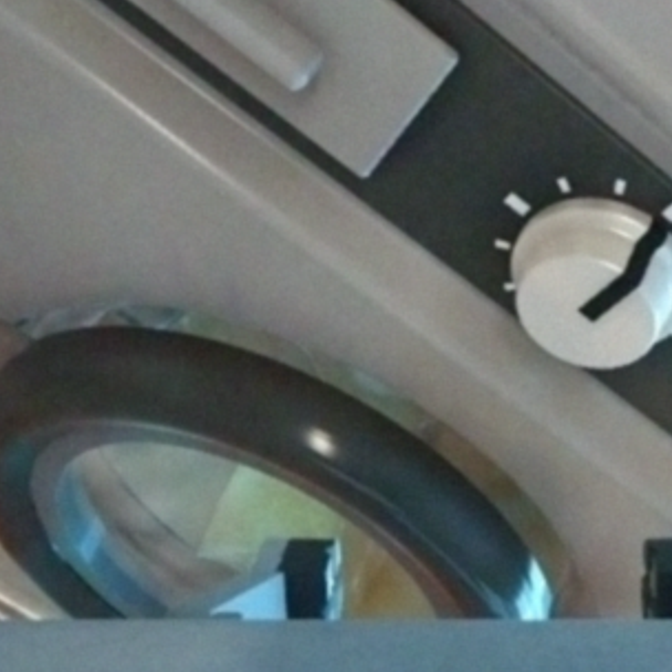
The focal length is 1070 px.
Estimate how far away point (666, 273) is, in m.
0.279
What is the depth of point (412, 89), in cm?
26.7
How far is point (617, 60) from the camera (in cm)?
24.9
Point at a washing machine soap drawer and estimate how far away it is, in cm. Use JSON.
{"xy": [284, 45], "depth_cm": 25.9}
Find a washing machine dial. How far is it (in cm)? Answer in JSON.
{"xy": [586, 250], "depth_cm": 27.0}
